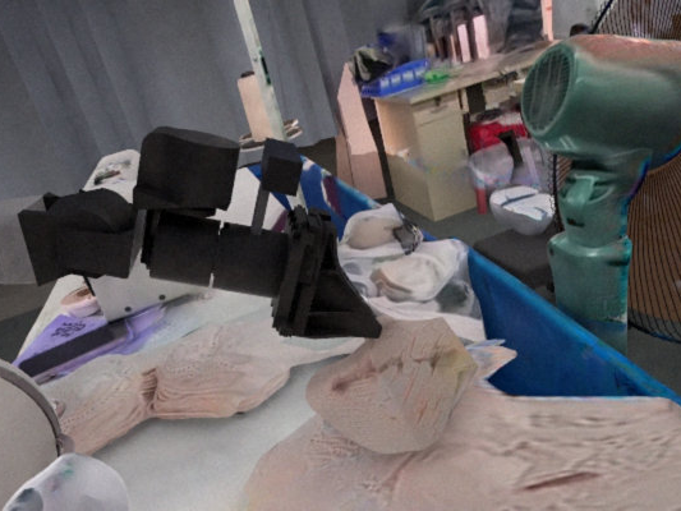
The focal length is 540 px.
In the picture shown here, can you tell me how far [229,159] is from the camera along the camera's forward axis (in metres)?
0.406

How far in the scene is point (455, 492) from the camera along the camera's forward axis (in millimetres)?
397

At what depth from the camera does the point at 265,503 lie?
0.440 m

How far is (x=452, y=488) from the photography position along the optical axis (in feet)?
1.311

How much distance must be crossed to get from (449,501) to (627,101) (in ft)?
1.313

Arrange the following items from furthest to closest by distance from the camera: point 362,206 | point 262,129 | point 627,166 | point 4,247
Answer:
point 362,206, point 262,129, point 627,166, point 4,247

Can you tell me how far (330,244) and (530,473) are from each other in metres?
0.229

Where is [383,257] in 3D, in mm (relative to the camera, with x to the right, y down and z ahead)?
(66, 3, 822)

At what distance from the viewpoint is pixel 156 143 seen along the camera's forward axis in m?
0.394

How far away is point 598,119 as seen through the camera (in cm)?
52.6

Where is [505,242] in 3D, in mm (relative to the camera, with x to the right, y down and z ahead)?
(553, -45, 1826)

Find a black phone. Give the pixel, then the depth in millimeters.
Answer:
[95, 346], 793 millimeters

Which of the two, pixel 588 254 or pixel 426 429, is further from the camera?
pixel 588 254

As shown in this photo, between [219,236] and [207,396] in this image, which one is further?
[207,396]

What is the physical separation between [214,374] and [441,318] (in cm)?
24.4

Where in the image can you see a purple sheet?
(40, 344)

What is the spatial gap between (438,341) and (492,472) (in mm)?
107

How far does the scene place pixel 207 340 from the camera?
0.622 m

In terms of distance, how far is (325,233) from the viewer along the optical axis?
16.75 inches
